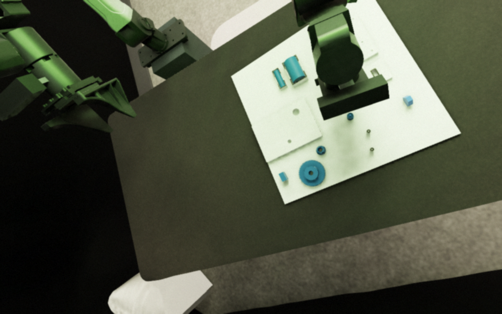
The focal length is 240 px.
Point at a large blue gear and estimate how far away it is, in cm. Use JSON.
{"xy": [310, 182], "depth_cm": 55.6}
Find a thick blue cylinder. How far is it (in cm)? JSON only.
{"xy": [295, 67], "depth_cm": 56.6}
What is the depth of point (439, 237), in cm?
114.7
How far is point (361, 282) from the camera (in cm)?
126.6
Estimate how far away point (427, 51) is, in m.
0.494
